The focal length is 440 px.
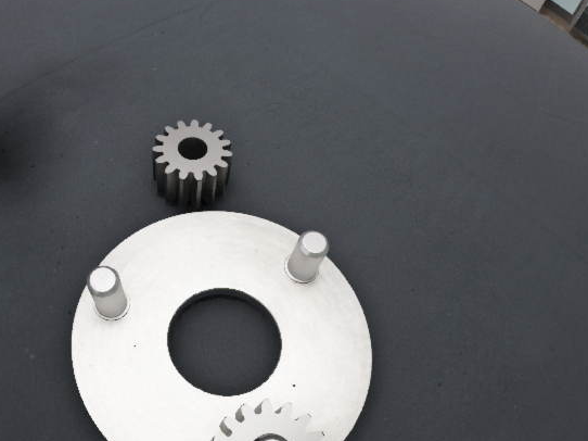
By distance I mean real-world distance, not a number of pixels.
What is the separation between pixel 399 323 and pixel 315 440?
9.0 centimetres

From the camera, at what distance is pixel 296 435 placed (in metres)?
0.148

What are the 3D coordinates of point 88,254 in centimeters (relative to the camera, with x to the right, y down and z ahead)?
(-10.2, 1.9, 20.1)

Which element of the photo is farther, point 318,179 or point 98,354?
point 318,179

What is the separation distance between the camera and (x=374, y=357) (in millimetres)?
206

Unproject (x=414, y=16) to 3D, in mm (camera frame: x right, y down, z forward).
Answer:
(129, -214, 415)

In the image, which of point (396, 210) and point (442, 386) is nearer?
point (442, 386)

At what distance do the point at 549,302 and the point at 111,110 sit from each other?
30.8cm

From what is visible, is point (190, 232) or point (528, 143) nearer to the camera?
point (190, 232)

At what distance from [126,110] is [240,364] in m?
0.170

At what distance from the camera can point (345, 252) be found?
0.236 meters

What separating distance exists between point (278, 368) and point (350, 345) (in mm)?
36

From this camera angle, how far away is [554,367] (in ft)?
0.724

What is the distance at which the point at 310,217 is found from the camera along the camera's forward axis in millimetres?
244

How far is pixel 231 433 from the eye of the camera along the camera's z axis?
14.5 cm

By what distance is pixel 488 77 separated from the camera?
380 millimetres

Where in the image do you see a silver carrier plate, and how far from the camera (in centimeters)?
[160, 278], 19.6 centimeters

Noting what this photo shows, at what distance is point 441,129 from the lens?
1.032 feet
